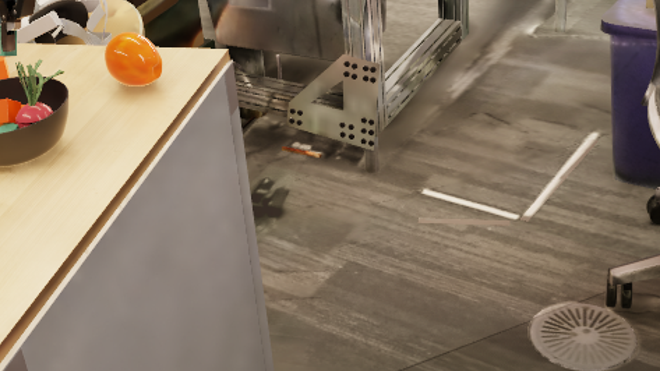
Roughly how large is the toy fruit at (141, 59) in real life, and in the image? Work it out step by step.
Physical span ~ 8.3 cm
Endpoints: (105, 59), (161, 59)
Span in pixels = 161 - 105 = 56 px
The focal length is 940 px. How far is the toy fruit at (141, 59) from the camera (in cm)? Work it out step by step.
Distance = focal length * physical span / span in pixels = 940 * 8.3 / 56 = 139.3 cm
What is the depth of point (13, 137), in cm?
117.8
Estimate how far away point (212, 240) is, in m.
1.448
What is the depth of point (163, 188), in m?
1.262
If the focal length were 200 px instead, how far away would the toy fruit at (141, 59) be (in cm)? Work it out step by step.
Distance = focal length * physical span / span in pixels = 200 * 8.3 / 56 = 29.6 cm
